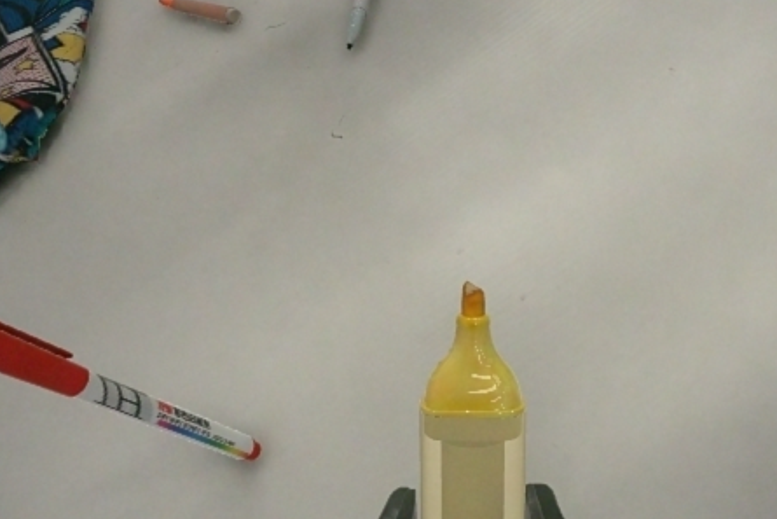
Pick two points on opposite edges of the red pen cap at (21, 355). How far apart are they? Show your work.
Actual size ~ 1.4 cm
Edges: (14, 378), (29, 335)
Size in pixels = sqrt((29 - 14)**2 + (378 - 335)**2) = 46 px
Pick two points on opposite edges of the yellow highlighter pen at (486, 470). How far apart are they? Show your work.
Actual size ~ 2.3 cm
Edges: (421, 470), (525, 470)
Size in pixels = 525 - 421 = 104 px
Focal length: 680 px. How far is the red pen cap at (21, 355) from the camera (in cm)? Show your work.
Depth = focal length * actual size / size in pixels = 680 * 1.4 / 46 = 20.7 cm
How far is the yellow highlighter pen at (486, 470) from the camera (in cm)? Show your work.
Depth = focal length * actual size / size in pixels = 680 * 2.3 / 104 = 15.0 cm
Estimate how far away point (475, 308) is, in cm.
14.7
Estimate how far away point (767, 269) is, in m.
0.27
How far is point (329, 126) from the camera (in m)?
0.41
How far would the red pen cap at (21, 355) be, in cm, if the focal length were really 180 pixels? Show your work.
Depth = focal length * actual size / size in pixels = 180 * 1.4 / 46 = 5.5 cm
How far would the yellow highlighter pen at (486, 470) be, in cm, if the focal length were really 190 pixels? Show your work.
Depth = focal length * actual size / size in pixels = 190 * 2.3 / 104 = 4.2 cm
